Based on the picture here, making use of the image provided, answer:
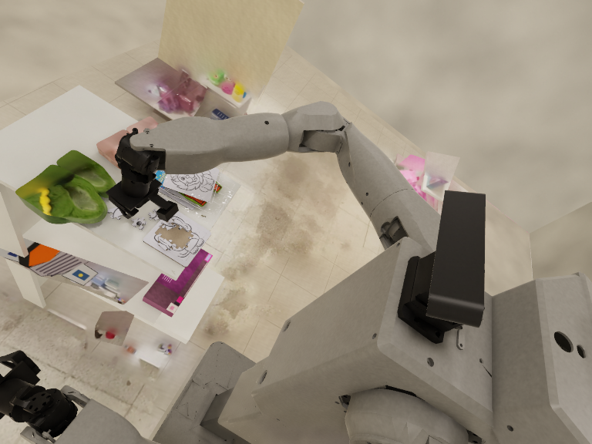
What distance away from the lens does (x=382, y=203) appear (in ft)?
2.286

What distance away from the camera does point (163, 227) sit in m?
0.895

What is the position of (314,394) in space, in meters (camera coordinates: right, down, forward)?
(0.028, 0.270, 0.532)

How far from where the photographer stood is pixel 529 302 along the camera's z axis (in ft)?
1.406

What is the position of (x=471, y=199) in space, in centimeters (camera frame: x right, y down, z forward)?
(19.9, -2.6, 38.5)

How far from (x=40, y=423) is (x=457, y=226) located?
72.2cm

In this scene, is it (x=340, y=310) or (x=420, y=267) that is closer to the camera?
(x=420, y=267)

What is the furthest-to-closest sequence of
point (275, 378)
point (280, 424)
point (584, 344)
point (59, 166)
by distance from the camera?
1. point (59, 166)
2. point (280, 424)
3. point (275, 378)
4. point (584, 344)

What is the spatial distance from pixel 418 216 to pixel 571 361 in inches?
13.11

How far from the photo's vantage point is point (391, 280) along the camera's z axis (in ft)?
1.427

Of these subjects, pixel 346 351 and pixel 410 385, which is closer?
pixel 410 385

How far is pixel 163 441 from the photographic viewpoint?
123.1cm

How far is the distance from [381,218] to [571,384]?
403 millimetres

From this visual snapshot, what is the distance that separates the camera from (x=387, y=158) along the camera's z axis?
0.759 m

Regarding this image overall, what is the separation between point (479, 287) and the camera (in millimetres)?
298

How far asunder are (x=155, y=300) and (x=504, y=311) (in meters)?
1.088

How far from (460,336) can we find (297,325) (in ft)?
1.111

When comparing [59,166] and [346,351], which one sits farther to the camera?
[59,166]

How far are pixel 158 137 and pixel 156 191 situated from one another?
19.3cm

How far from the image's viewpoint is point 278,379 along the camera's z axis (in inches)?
22.92

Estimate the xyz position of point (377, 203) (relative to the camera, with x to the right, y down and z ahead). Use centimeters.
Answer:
(16.9, -3.9, 70.6)

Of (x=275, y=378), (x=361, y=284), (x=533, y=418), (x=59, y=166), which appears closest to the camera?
(x=533, y=418)

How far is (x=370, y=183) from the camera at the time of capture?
0.724 metres
